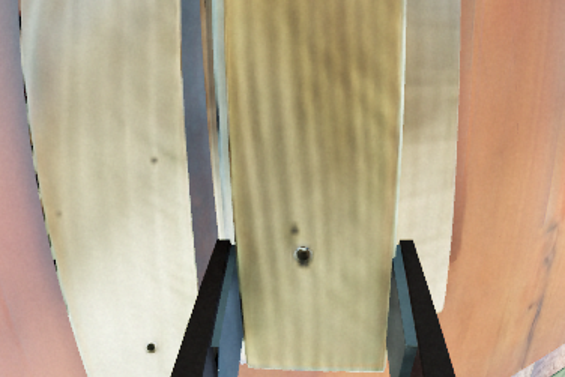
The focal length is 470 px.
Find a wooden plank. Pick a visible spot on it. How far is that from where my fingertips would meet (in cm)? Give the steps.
Where the fingertips would meet: pixel (315, 277), depth ≈ 15.0 cm
Wooden plank: pixel (331, 171), depth ≈ 12.7 cm
Forward = object depth - fingertip depth = 12.7 - 15.0 = -2.3 cm
Right of the fingertips ≈ 0.5 cm
Down from the fingertips ≈ -3.1 cm
Straight-line distance = √(forward² + right² + down²) = √((-2.3)² + 0.5² + (-3.1)²) = 3.9 cm
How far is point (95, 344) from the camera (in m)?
0.16
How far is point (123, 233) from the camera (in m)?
0.15
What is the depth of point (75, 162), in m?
0.14
